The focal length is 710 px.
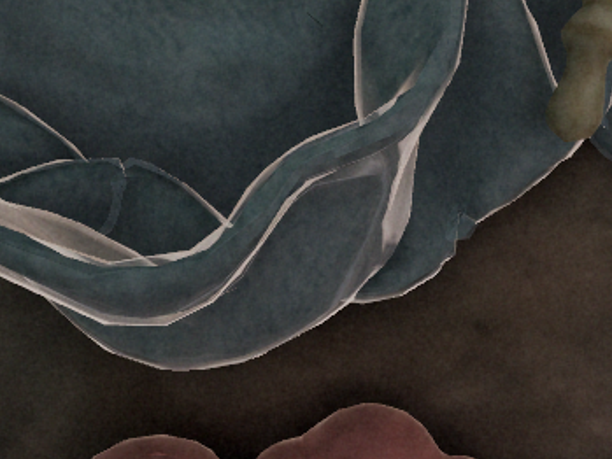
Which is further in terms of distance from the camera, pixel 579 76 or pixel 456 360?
pixel 456 360

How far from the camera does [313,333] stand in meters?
0.094

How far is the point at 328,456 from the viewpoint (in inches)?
3.14

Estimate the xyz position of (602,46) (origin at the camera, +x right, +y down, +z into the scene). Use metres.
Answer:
(0.031, -0.019, 0.070)

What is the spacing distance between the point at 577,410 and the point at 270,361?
0.041 m

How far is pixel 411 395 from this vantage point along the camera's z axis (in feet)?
0.305

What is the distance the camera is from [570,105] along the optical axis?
69mm

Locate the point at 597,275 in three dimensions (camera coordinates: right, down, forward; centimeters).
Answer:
(3.8, 0.6, 8.9)

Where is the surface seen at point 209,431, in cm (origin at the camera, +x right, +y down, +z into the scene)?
(-1.2, 2.6, 9.6)

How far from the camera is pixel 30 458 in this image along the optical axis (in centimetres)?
9.9

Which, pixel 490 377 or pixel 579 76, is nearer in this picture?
pixel 579 76

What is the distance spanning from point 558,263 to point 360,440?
3.4 cm

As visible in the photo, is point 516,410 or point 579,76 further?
point 516,410

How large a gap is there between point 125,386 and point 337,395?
0.028 meters

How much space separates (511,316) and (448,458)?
0.020m

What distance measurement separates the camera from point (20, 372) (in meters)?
0.098

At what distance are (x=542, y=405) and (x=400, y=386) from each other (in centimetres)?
1.9

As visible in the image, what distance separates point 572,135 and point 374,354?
0.039 meters

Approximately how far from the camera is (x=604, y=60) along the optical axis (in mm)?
71

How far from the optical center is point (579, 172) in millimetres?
88

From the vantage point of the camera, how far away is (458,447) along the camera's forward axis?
0.093m
